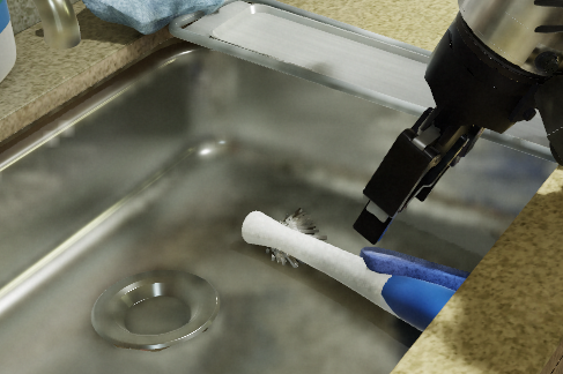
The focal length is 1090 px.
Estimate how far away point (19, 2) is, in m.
1.04
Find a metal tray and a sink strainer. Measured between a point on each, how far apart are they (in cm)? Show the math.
Metal tray: at (302, 35), depth ~ 103.6 cm
Sink strainer: at (143, 316), depth ~ 97.6 cm
Difference in the image plane ~ 30.2 cm
Depth difference = 103.6 - 97.6 = 6.0 cm
Distance = sqrt(difference in the image plane**2 + depth difference**2) = sqrt(30.2**2 + 6.0**2) = 30.8 cm
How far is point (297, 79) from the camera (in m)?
1.09
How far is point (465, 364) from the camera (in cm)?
66.3
